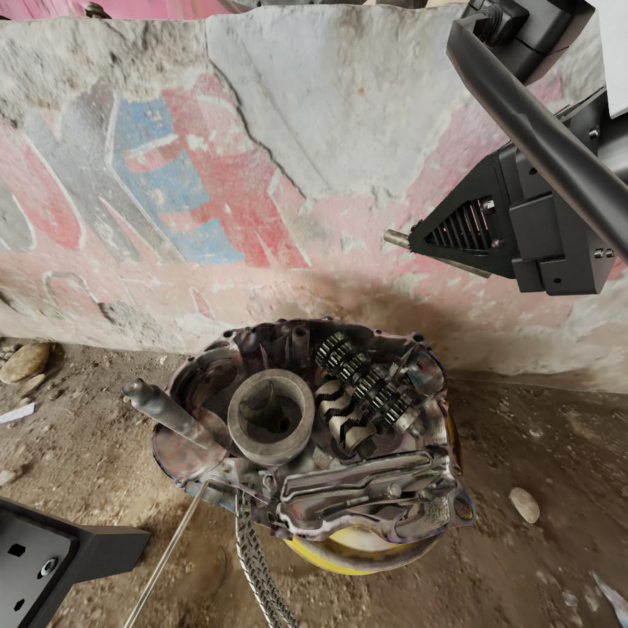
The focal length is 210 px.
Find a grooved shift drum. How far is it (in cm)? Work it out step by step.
Position in the image: (346, 425)
Opposite edges: (329, 428), (359, 408)
Size in pixels = √((359 - 329)² + (428 - 408)²) = 36 px
True size ≈ 3.4 cm
Depth = focal length · true size / size in pixels = 210 · 3.4 / 36 = 19.8 cm
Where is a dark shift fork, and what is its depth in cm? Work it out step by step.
Position in the image: (260, 416)
Opposite edges: (246, 420), (280, 405)
Size in pixels = √((280 - 246)² + (420 - 405)²) = 37 px
True size ≈ 3.8 cm
Depth = focal length · true size / size in pixels = 210 · 3.8 / 37 = 21.6 cm
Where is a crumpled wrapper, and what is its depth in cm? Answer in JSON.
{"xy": [618, 606], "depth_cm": 29.4}
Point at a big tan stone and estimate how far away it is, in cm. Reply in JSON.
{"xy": [12, 373], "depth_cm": 53.8}
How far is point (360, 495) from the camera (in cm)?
18.8
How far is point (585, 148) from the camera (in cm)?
3.8
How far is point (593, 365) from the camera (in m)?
0.451
